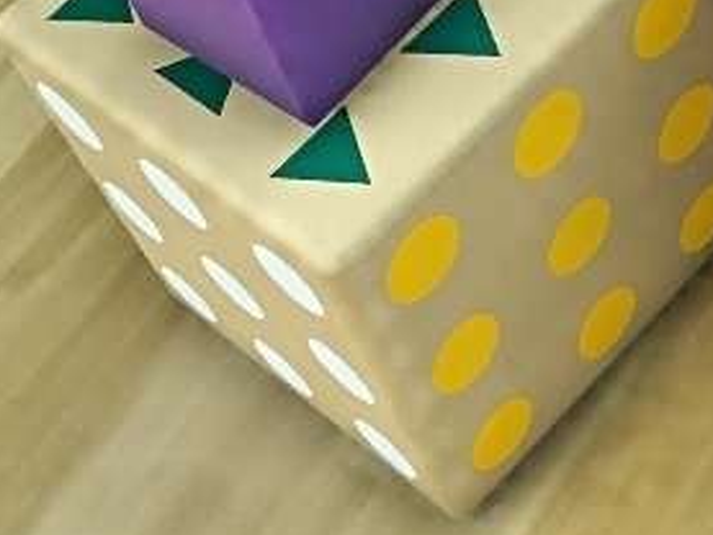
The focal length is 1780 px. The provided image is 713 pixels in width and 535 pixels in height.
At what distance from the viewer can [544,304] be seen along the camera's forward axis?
7.37 inches

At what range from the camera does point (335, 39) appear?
16.3cm

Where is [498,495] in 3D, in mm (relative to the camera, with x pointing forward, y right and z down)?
(202, 16, 26)

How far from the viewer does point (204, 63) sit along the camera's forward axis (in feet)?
0.574

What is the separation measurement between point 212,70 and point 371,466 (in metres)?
0.057

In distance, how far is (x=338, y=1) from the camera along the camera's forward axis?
0.160 meters

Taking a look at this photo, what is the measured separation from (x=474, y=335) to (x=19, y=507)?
7.0 centimetres

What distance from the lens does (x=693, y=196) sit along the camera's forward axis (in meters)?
0.198

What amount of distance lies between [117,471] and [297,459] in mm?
23

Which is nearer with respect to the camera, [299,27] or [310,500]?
[299,27]

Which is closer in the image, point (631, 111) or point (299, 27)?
point (299, 27)

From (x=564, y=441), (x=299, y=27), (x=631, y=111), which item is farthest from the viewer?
(x=564, y=441)

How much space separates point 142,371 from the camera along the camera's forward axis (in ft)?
0.740

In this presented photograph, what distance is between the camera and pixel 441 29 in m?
0.169

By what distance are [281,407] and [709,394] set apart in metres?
0.052

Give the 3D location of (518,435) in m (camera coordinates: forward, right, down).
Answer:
(0.198, 0.018, 0.019)

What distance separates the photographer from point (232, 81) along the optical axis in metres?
0.173
